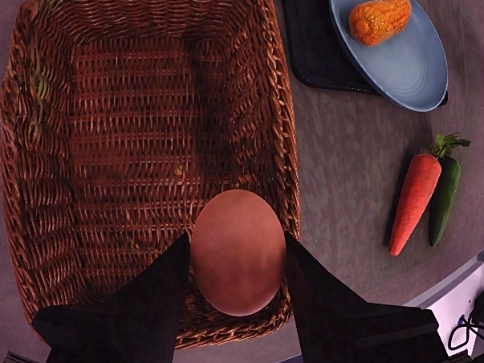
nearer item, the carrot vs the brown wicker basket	the brown wicker basket
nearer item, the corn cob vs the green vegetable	the corn cob
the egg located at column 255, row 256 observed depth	10.3 cm
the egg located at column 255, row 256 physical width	4.1 cm
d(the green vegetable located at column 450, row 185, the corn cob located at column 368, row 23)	22.7 cm
